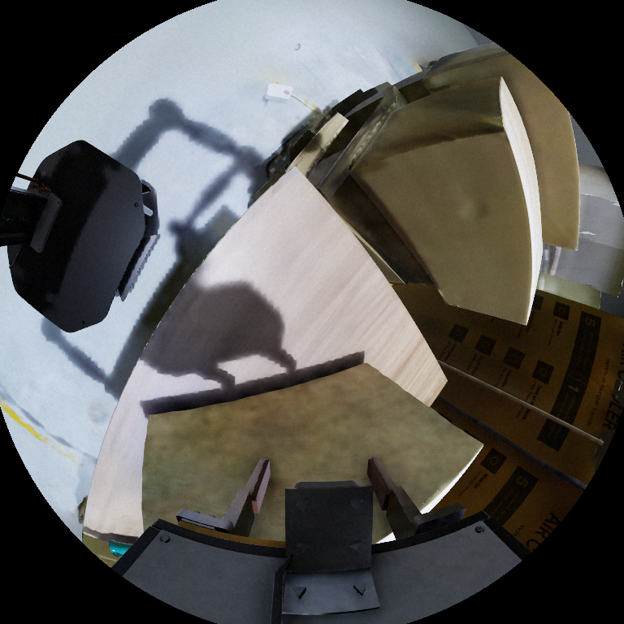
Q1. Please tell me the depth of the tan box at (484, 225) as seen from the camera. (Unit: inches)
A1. 10.2

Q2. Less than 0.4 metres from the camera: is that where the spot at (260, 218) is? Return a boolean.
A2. true

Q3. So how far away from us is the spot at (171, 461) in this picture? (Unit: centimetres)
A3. 13.6

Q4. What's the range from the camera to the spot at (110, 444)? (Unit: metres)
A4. 0.169

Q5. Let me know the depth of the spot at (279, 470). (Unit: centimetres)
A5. 14.5

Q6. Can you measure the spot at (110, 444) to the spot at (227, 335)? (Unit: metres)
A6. 0.235

